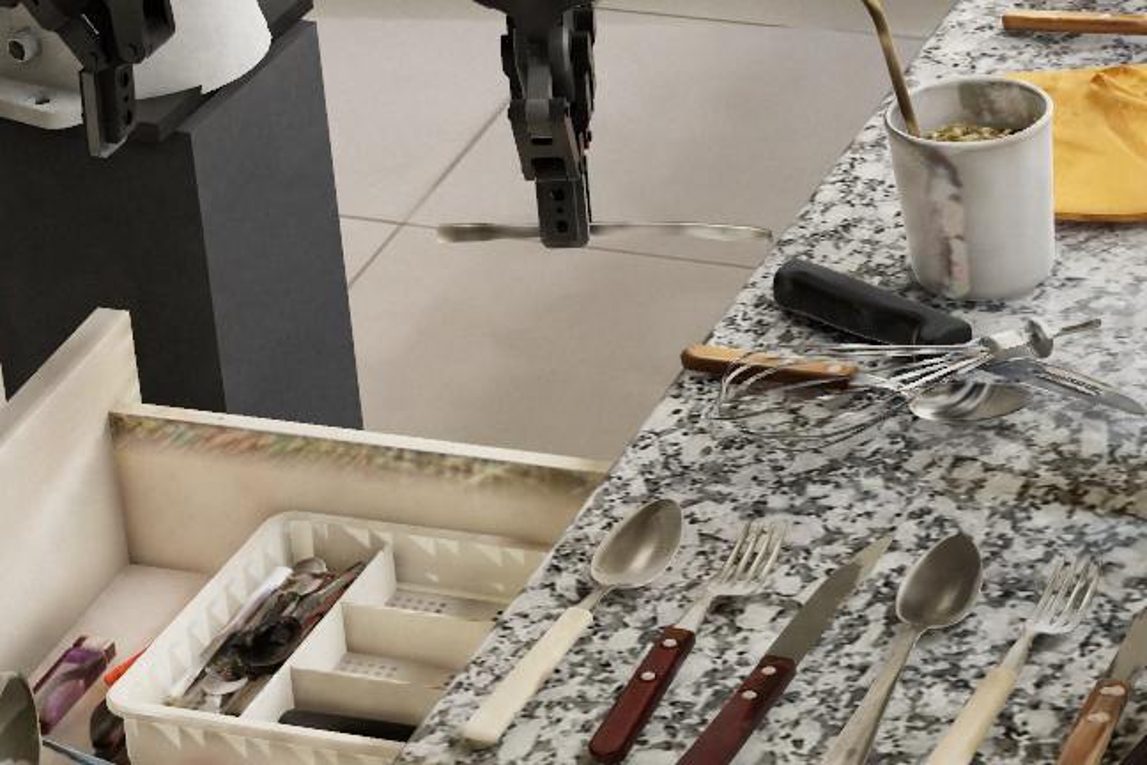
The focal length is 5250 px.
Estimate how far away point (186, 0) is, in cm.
272.5
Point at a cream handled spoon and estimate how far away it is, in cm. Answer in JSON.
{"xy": [622, 556], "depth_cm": 228.3}
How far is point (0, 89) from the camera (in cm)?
274.6
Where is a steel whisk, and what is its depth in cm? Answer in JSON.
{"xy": [1006, 349], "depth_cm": 237.7}
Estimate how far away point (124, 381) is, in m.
2.626
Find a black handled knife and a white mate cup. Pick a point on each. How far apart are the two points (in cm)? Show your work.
Black handled knife: at (908, 326), depth ≈ 241.8 cm
White mate cup: at (983, 190), depth ≈ 243.3 cm
Gap in the image plane ≈ 7.3 cm
Depth gap = 243.3 − 241.8 = 1.5 cm
Total distance = √(gap in the image plane² + depth gap²) = √(7.3² + 1.5²) = 7.5 cm
